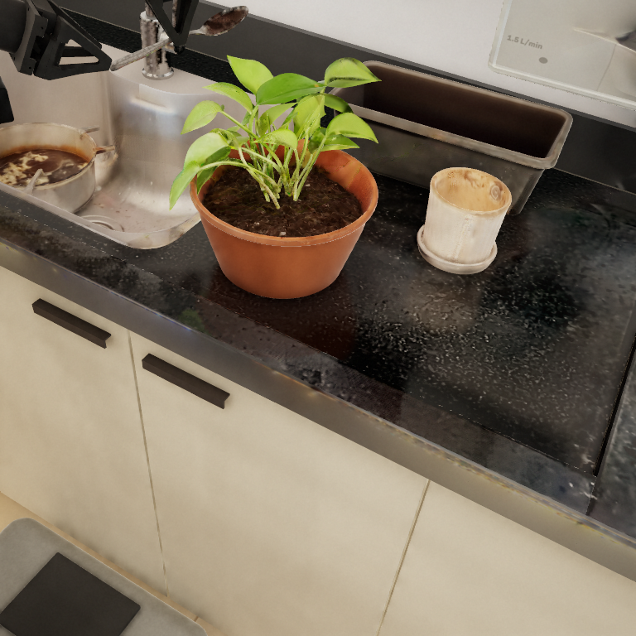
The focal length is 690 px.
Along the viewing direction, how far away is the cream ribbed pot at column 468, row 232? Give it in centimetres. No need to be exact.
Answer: 82 centimetres
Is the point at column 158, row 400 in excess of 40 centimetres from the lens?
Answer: yes
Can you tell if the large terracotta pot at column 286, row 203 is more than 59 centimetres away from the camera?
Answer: yes
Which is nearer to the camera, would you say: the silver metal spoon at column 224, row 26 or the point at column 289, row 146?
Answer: the point at column 289, row 146
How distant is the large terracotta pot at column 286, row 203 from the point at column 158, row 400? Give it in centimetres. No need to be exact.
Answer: 32 centimetres
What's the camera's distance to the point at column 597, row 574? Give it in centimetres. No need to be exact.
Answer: 68 centimetres
